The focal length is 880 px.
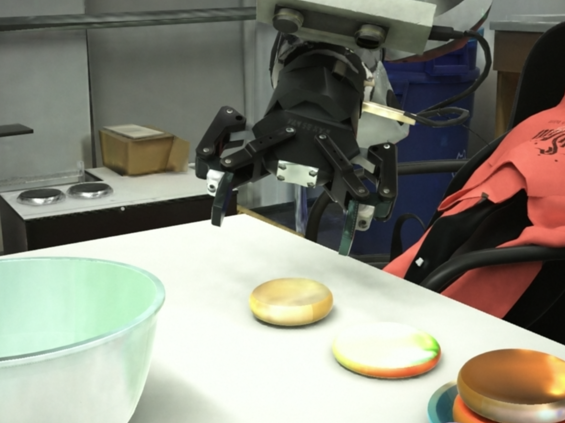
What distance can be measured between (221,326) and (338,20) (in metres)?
0.242

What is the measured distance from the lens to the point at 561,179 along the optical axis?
3.979 feet

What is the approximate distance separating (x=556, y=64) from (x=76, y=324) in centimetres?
126.8

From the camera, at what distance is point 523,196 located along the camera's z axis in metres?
1.323

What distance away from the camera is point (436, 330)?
61.2 centimetres

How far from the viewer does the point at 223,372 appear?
1.809 ft

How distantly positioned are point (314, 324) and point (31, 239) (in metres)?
1.742

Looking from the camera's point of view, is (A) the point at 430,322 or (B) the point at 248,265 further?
(B) the point at 248,265

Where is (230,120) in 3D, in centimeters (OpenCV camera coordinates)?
(-4.0, -6.9, 66.9)

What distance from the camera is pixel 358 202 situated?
634 mm

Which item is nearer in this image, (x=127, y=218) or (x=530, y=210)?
(x=530, y=210)

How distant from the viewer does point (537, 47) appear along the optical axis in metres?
1.647

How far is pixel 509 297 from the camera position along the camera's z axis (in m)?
1.214

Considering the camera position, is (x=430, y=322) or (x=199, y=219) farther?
(x=199, y=219)

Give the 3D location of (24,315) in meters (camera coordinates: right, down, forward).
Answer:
(-0.155, 0.063, 0.527)

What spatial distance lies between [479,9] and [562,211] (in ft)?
1.797

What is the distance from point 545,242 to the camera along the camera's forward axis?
1.174m
